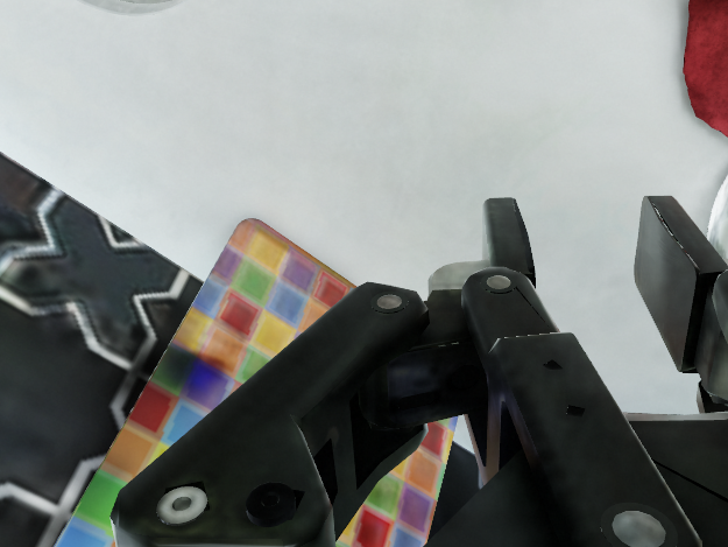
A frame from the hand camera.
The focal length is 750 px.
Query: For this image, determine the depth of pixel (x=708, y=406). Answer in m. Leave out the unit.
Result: 0.127
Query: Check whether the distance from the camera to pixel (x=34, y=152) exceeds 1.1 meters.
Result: no
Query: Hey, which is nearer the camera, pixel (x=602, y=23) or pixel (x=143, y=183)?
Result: pixel (x=602, y=23)
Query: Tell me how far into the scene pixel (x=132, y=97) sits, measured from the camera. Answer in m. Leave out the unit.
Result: 0.503
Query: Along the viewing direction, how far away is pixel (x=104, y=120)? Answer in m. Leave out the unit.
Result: 0.519
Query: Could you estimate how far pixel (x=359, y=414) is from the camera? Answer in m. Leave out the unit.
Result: 0.130
